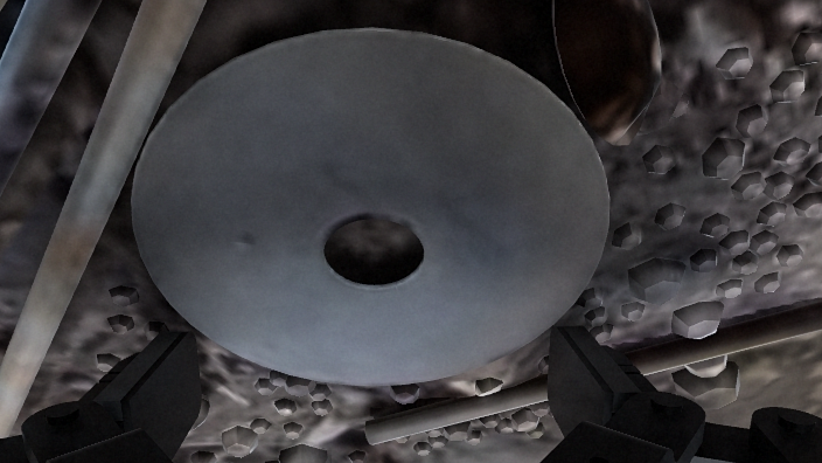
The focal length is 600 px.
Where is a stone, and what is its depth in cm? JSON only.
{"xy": [624, 33], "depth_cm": 9.1}
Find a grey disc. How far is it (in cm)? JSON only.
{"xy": [236, 230], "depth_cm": 11.6}
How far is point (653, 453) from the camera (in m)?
0.08
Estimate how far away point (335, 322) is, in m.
0.14
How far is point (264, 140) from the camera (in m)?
0.10
